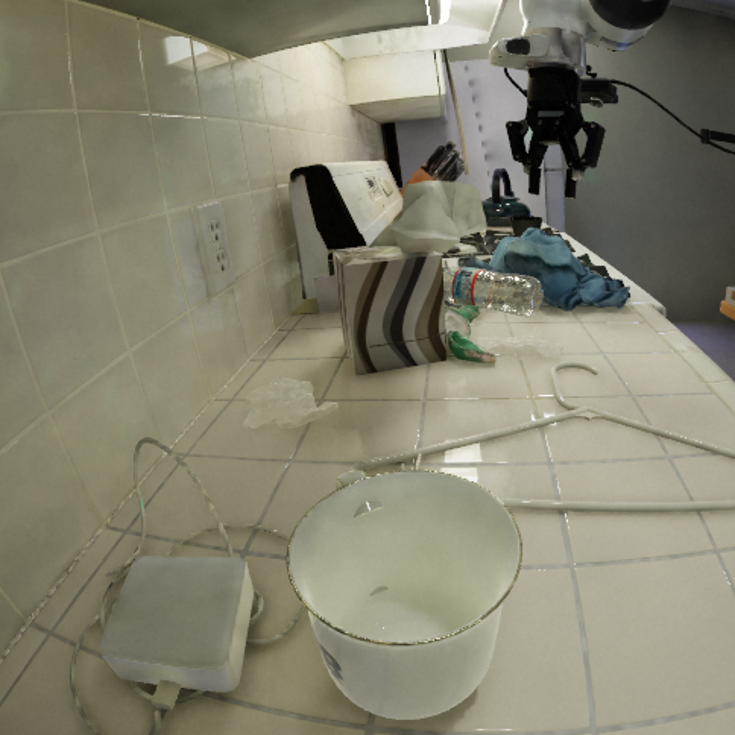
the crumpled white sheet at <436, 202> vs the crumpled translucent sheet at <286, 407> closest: the crumpled translucent sheet
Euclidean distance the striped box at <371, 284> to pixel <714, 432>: 38.9 cm
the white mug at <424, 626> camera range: 22.2 cm
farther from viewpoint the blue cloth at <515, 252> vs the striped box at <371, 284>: the blue cloth
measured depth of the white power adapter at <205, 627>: 19.4 cm
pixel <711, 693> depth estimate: 14.5 cm
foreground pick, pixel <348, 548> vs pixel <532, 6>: pixel <348, 548>
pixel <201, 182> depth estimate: 48.4 cm
